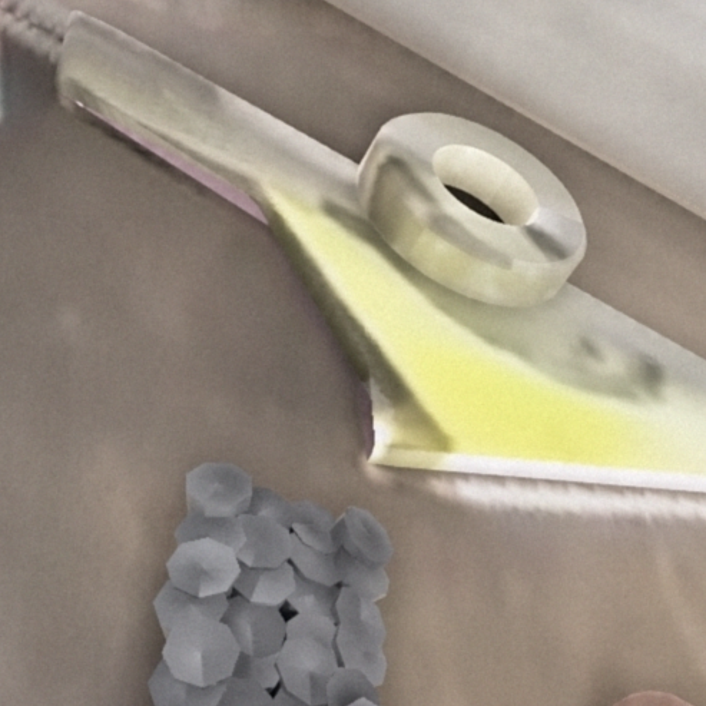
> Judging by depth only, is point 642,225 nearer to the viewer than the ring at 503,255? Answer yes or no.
No
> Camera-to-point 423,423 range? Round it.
13 cm
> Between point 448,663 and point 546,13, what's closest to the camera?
Point 448,663
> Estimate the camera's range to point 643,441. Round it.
15 cm
